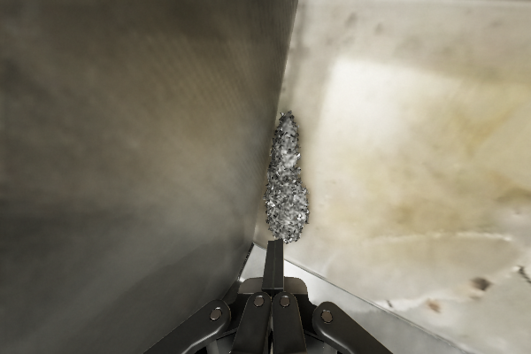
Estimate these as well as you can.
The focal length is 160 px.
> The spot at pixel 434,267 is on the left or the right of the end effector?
Right
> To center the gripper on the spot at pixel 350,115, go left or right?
Right
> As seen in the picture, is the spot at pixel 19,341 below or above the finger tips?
Below
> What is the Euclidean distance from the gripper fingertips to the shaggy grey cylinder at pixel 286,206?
Approx. 7.5 centimetres
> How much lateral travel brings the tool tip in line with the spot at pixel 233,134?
3.3 centimetres to the left
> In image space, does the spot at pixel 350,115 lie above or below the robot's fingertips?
Above
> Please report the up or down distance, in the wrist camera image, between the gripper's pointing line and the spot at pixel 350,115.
9.9 centimetres up
